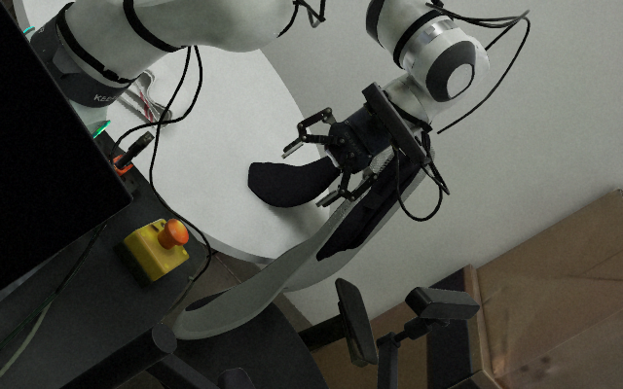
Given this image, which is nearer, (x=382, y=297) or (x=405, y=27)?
(x=405, y=27)

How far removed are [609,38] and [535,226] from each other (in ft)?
2.14

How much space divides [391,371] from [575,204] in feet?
5.08

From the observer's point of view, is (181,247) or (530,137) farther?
(530,137)

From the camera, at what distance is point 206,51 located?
5.641 feet

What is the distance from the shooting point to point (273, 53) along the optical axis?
2.26 m

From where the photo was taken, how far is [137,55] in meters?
0.81

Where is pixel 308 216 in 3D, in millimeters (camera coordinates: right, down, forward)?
(-8, 52, 1661)

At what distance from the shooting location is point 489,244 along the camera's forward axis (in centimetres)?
243.1

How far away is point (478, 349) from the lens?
2052mm

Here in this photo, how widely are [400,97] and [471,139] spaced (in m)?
1.28

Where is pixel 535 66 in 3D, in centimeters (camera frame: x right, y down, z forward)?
(68.3, -39.0, 214.1)

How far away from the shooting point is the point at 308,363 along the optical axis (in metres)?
1.80

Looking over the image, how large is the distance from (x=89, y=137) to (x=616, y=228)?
1962 millimetres

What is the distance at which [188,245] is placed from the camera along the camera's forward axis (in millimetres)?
1120

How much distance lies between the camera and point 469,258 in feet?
8.09

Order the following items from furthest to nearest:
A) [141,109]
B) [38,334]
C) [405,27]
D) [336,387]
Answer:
[336,387]
[141,109]
[405,27]
[38,334]
